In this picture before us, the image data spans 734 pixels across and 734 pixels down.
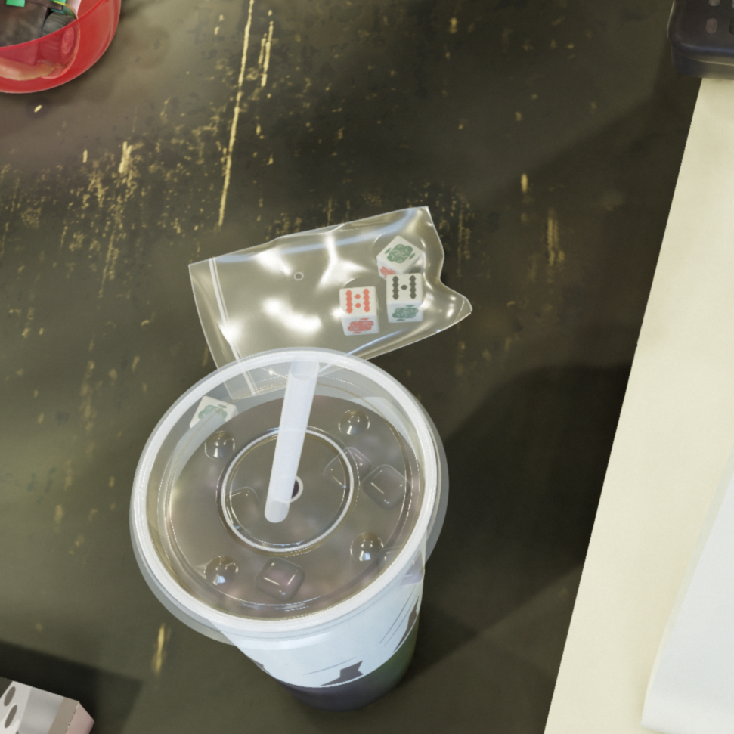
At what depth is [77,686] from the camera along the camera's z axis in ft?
1.649

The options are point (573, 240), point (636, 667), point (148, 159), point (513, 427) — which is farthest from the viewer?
point (148, 159)

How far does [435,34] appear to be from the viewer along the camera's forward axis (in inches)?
25.92

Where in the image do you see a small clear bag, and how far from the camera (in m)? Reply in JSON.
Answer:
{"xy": [358, 311], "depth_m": 0.557}

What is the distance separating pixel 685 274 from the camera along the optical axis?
0.470m

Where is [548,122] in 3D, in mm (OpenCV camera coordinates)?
(89, -120, 623)

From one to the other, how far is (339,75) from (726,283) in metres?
0.262

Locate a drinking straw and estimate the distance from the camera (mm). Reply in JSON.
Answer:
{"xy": [305, 379], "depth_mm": 313}

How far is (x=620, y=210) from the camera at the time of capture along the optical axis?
23.34 inches

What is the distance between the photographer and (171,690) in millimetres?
498

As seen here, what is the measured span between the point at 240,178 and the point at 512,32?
16.2 centimetres

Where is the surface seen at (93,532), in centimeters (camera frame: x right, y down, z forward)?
(-11.5, 7.0, 53.5)

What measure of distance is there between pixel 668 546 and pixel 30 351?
310 mm

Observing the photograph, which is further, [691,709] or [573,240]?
[573,240]

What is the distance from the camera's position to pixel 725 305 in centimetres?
46.2

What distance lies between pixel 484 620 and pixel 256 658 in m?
0.127

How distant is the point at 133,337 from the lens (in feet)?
1.909

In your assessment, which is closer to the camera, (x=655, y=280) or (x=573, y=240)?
(x=655, y=280)

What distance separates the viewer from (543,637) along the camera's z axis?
49.5 centimetres
